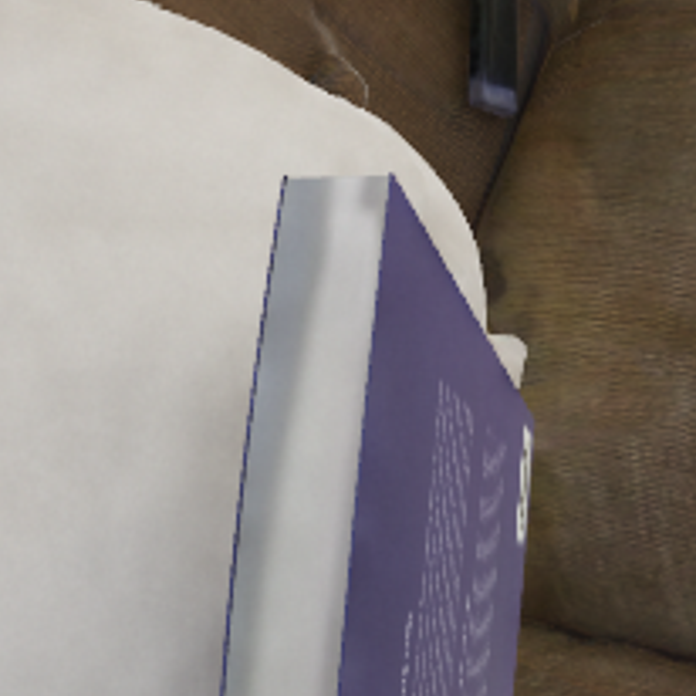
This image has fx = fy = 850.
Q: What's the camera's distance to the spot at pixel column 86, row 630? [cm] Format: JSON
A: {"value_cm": 20.5}
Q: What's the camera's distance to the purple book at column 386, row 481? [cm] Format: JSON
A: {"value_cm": 12.9}
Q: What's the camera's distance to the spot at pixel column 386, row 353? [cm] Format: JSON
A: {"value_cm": 12.7}
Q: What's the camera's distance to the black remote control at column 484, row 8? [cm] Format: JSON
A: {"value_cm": 51.3}
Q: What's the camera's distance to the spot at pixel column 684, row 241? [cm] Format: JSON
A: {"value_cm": 45.8}
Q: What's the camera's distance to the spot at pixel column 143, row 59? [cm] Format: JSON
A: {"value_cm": 24.6}
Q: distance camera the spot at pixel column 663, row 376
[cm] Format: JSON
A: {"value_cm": 44.3}
